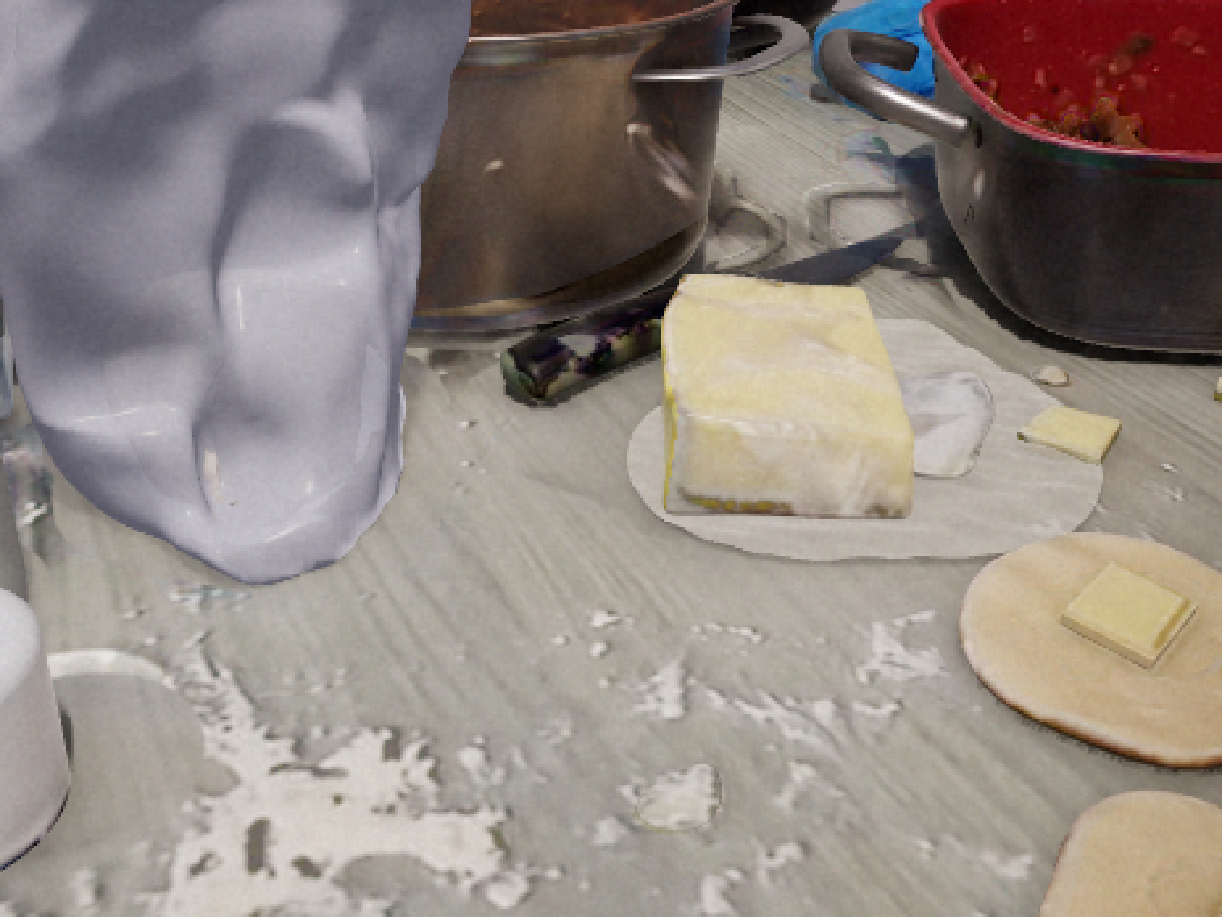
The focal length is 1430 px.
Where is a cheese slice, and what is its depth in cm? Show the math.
Position in the image: (1099, 615)
Opposite edges: (1084, 590), (1175, 637)
Apparent size = √((1175 - 1084)² + (637 - 590)²) = 102 px
True size ≈ 2.8 cm
Depth = focal length × true size / apparent size = 1430 × 2.8 / 102 = 39.3 cm
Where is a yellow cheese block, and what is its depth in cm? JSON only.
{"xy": [786, 386], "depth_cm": 47.3}
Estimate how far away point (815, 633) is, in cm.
42.2
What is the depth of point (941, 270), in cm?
65.7
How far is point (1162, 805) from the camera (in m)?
0.354
